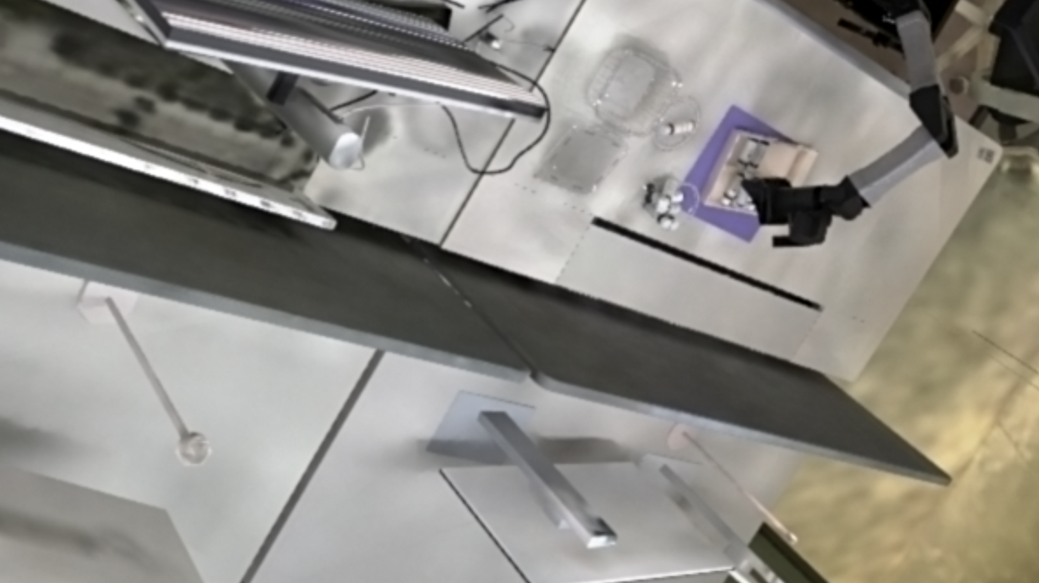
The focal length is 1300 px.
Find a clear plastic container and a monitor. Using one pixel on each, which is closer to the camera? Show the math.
Clear plastic container: pixel (652, 97), depth: about 264.3 cm
Monitor: pixel (354, 35), depth: about 182.6 cm
Comparison: 182.6 < 264.3
Closer to the camera: monitor
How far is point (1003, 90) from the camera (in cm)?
383.0
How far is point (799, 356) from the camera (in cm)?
341.0
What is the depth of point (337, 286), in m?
2.104
